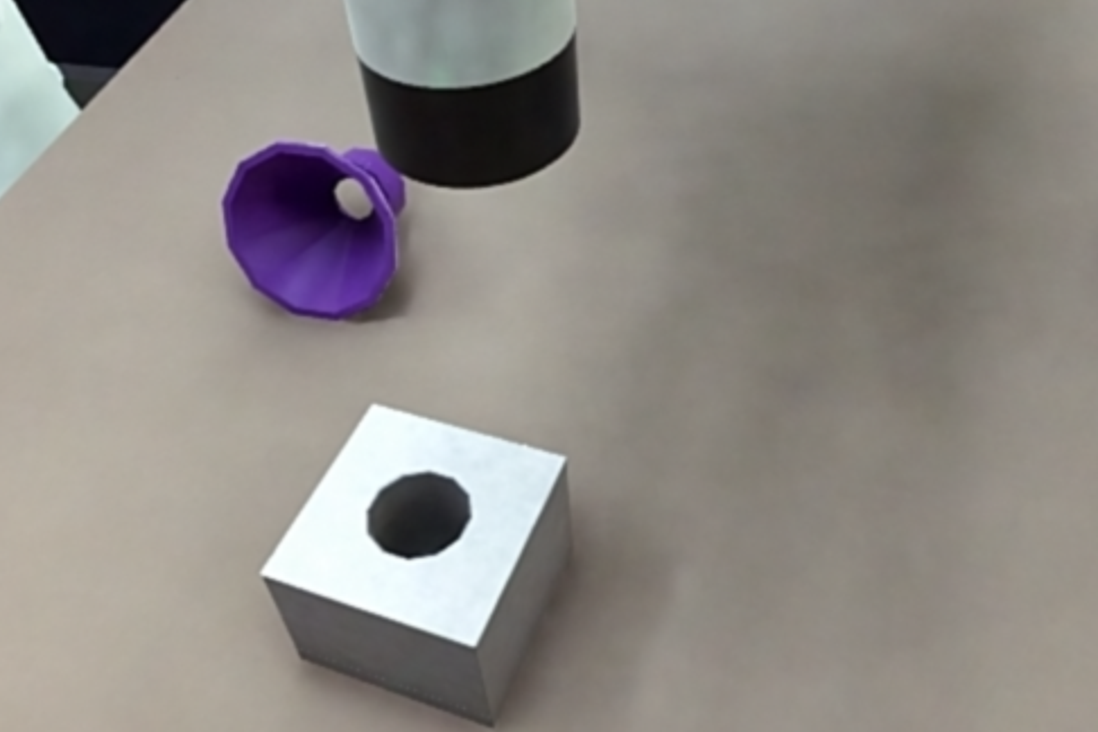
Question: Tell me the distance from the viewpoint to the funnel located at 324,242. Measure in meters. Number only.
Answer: 0.372

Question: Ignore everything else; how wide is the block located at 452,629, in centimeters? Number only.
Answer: 6.6

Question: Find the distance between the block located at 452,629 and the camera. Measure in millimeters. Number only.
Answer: 230

